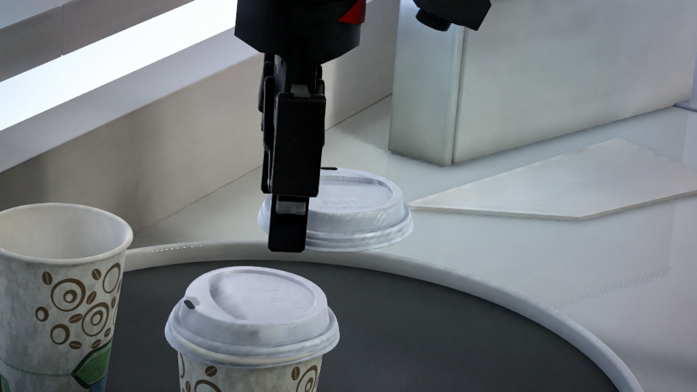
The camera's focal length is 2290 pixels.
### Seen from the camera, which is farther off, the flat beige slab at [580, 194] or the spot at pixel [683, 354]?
flat beige slab at [580, 194]

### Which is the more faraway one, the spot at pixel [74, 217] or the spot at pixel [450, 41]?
spot at pixel [450, 41]

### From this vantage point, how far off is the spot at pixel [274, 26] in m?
1.30

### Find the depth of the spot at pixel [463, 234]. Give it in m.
1.74

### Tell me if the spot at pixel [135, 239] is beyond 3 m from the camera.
Nope

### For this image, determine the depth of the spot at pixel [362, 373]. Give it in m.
1.46

